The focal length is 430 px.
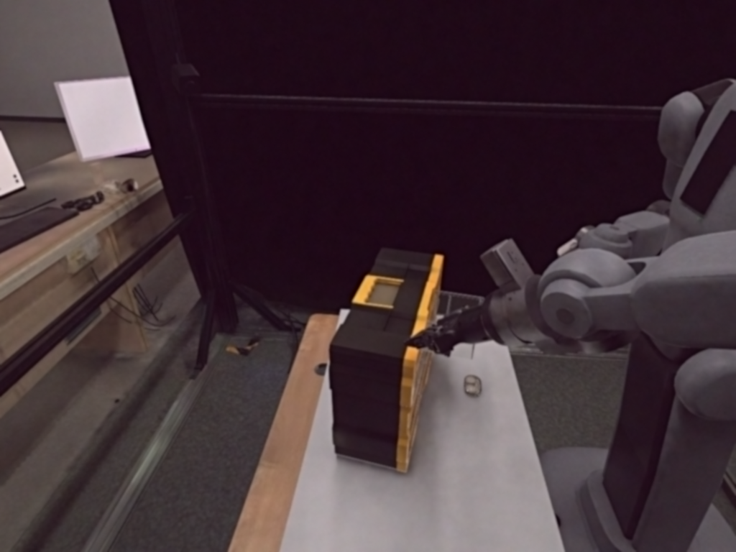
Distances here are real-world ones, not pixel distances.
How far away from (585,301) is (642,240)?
2.006 ft

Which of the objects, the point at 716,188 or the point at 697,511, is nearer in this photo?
the point at 716,188

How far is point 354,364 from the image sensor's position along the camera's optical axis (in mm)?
746

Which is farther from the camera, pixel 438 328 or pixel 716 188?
pixel 716 188

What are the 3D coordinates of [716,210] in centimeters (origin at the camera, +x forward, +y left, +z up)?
(63.6, -52.0, 9.8)

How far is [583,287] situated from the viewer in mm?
417

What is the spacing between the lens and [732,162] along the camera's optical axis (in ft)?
2.017

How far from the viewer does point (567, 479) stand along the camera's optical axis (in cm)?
125.4

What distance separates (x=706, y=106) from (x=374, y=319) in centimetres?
70.9

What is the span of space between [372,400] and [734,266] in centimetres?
58.5

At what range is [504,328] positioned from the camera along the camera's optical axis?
504mm

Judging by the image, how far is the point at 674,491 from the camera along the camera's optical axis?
2.912 feet

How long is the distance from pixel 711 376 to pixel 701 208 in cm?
27.2

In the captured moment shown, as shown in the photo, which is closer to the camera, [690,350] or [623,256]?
[690,350]

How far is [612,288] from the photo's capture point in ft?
1.297

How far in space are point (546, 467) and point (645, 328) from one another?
110.5 centimetres

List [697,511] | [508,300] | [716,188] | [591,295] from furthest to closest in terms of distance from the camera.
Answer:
[697,511] > [716,188] > [508,300] > [591,295]

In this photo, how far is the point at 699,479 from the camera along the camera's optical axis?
0.862m

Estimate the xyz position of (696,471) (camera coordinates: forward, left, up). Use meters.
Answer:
(0.851, -0.656, -0.391)

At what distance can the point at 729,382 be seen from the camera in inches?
27.09

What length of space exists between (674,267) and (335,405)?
616mm

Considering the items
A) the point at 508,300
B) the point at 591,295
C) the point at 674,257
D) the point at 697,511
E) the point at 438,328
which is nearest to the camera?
the point at 674,257

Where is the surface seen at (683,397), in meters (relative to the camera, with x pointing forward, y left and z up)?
(0.730, -0.541, -0.207)
